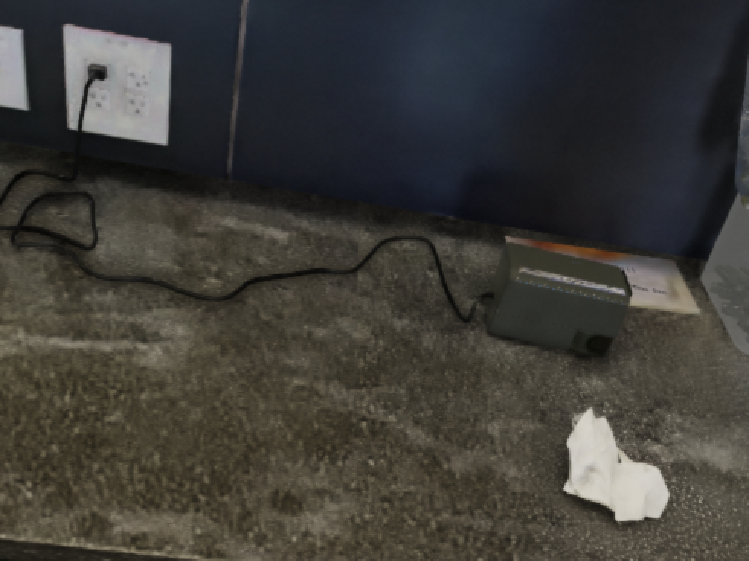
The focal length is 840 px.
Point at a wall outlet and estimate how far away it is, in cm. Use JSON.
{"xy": [115, 113], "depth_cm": 114.5}
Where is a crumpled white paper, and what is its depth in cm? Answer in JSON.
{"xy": [630, 499], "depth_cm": 87.5}
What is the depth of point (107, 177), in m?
1.161
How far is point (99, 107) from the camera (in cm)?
113.8
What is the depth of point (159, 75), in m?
1.108
